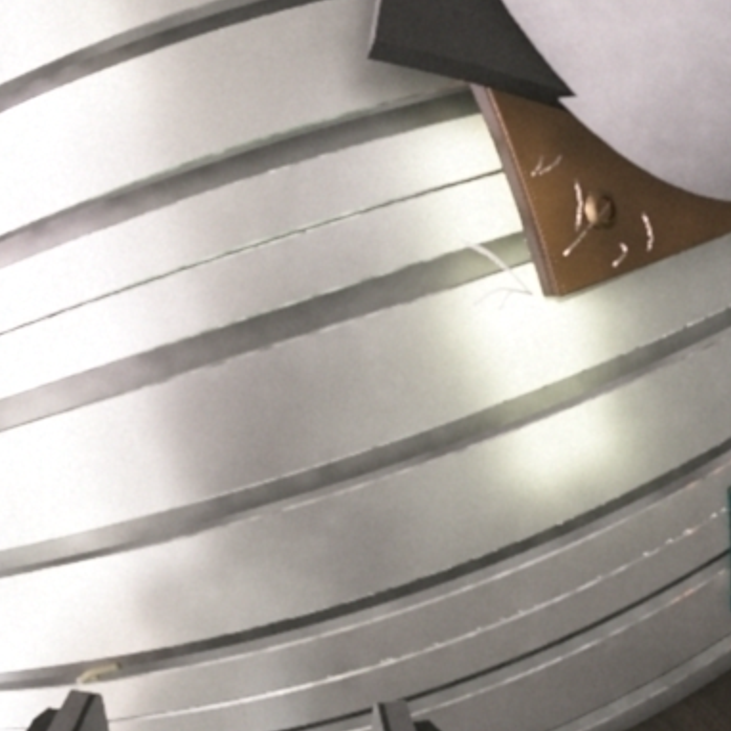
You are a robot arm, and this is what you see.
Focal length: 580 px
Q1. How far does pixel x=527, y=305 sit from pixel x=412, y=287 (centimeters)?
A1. Between pixel x=412, y=287 and pixel x=527, y=305, the distance is 3.0 centimeters.

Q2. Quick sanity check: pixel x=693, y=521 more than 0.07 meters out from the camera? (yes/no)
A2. Yes.

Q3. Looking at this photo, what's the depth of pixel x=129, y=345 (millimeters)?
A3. Pixel x=129, y=345 is at a depth of 132 millimeters.

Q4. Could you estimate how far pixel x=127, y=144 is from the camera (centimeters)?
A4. Pixel x=127, y=144 is at a depth of 12.6 centimeters.

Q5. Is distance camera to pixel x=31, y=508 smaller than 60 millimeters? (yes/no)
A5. No.

